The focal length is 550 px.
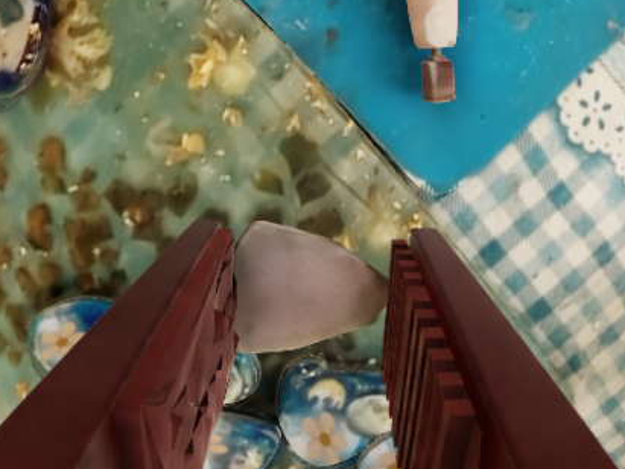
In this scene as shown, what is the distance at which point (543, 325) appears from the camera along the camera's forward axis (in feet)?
0.628

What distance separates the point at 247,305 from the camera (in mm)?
79

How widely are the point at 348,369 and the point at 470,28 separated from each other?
0.397 feet

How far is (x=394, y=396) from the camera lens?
0.068 meters

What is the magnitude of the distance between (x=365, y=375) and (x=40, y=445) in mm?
165

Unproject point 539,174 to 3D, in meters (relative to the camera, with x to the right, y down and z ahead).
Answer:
(0.076, -0.019, 0.174)

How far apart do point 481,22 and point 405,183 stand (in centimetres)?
5.6

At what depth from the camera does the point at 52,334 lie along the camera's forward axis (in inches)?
7.33

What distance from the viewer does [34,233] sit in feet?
0.591

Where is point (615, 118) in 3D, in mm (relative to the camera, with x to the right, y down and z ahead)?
(104, -38, 167)

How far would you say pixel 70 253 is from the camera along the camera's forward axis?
182 millimetres

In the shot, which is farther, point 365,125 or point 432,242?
point 365,125

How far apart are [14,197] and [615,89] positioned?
21.2 centimetres

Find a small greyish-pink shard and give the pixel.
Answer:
(300, 270)

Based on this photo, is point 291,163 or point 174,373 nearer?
point 174,373

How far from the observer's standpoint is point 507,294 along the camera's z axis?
0.188 metres

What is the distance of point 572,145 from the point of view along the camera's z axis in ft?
0.559

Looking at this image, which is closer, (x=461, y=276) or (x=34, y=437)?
(x=34, y=437)
